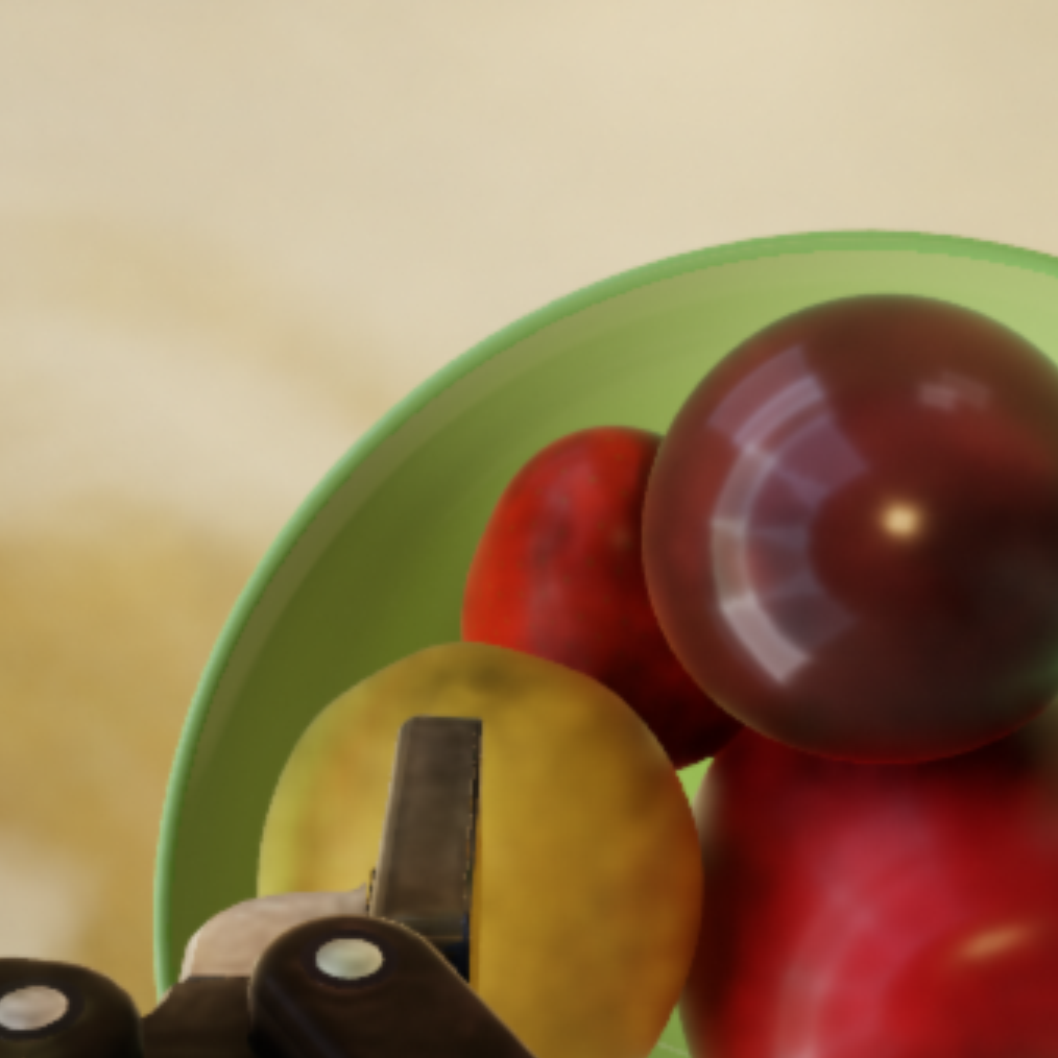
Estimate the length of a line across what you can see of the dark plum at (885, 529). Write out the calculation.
True span ≈ 5.1 cm
Edge pixels: (885, 294), (885, 762)
Span in the image = 762 - 294 = 468 px
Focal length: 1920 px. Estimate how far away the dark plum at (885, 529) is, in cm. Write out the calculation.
Depth = focal length · true span / span in the image = 1920 · 5.1 / 468 = 20.9 cm
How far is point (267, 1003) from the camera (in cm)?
11.4
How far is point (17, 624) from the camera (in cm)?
28.8
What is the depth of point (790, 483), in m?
0.20
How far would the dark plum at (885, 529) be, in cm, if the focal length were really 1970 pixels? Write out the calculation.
Depth = focal length · true span / span in the image = 1970 · 5.1 / 468 = 21.5 cm
